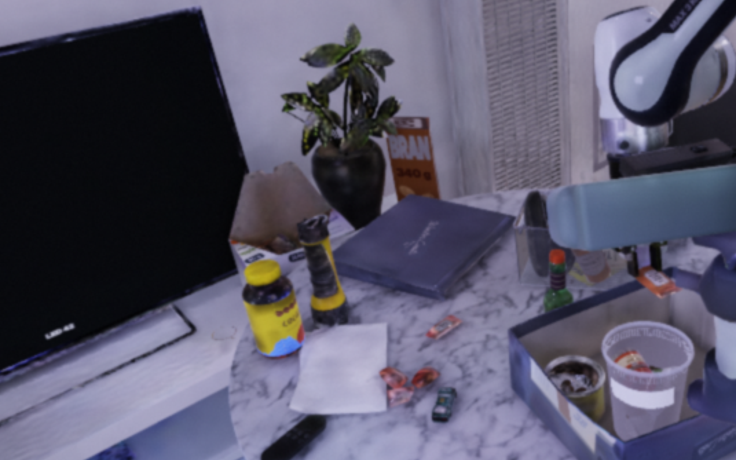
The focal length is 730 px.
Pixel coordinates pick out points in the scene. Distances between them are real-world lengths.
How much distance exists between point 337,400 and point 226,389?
70.9 cm

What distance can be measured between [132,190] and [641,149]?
1.063 metres

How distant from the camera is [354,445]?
1.054m

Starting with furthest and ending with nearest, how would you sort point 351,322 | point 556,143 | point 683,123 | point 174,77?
1. point 556,143
2. point 683,123
3. point 174,77
4. point 351,322

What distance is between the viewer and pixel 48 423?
1.444 metres

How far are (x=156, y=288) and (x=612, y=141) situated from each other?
1.084 metres

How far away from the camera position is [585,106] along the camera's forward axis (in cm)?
274.7

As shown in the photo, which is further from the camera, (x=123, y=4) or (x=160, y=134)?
(x=123, y=4)

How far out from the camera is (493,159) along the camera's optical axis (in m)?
2.315

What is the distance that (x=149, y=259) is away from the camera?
163.2 centimetres

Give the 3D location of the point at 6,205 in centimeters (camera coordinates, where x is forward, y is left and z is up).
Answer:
(146.7, 65.2, 4.3)

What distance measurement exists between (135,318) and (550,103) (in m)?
1.458

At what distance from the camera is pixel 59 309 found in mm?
1559

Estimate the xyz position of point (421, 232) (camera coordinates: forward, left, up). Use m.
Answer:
(1.531, -0.117, -0.004)

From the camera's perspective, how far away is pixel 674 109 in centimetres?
77.5

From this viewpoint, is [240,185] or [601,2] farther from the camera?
[601,2]

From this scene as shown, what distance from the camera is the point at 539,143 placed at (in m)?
2.465
